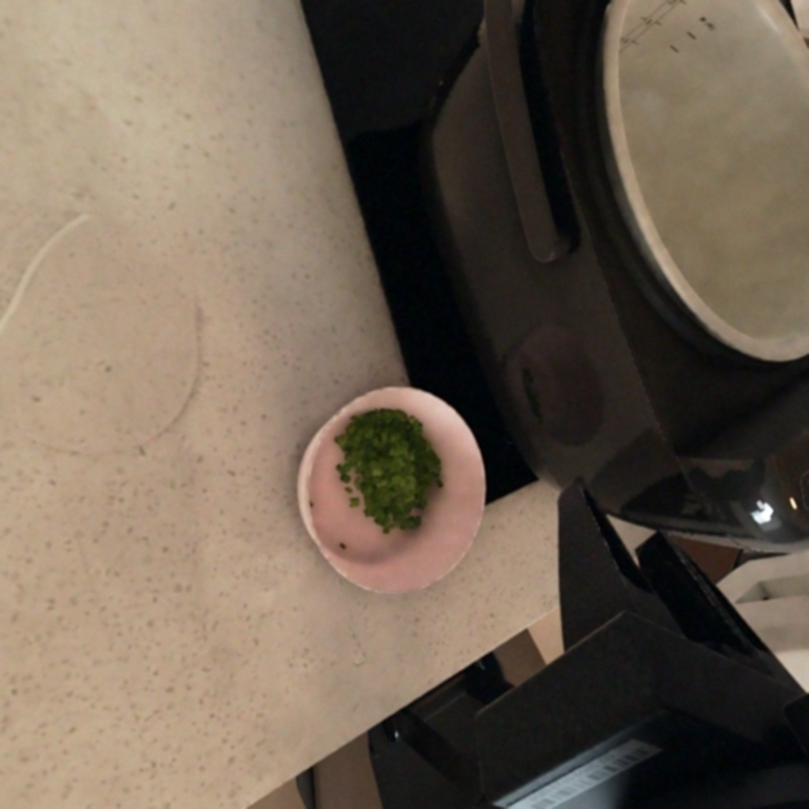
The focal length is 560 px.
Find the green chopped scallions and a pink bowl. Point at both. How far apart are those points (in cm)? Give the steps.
Green chopped scallions: at (399, 477), depth ≈ 35.9 cm
Pink bowl: at (415, 569), depth ≈ 34.3 cm
Difference across the image ≈ 5.5 cm
Depth difference = 35.9 - 34.3 = 1.6 cm
Straight-line distance = √(difference across the image² + depth difference²) = √(5.5² + 1.6²) = 5.7 cm
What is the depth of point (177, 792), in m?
0.296
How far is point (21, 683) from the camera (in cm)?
26.7
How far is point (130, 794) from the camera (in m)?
0.285
